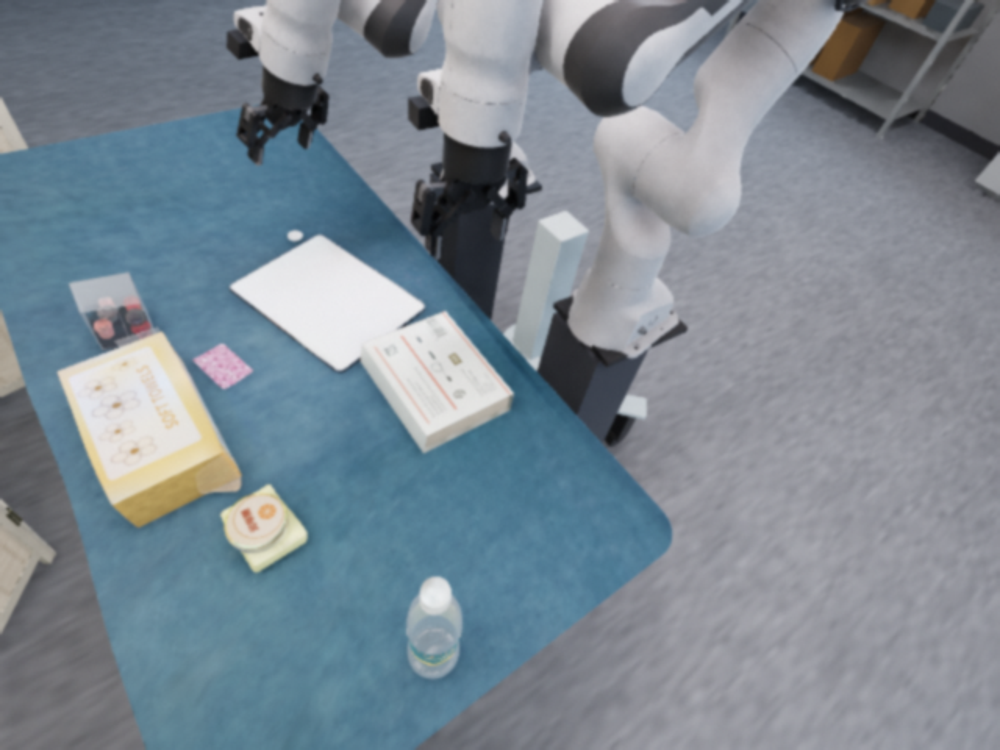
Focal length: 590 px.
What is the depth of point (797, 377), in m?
2.127
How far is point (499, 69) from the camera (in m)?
0.548
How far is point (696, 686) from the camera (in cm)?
143.0
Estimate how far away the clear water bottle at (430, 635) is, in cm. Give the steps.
Physical size ≈ 5.6 cm
Edges: (408, 635), (460, 635)
Apparent size = 460 − 408 = 52 px
Depth = focal length × physical size ÷ apparent size = 590 × 5.6 ÷ 52 = 63.5 cm
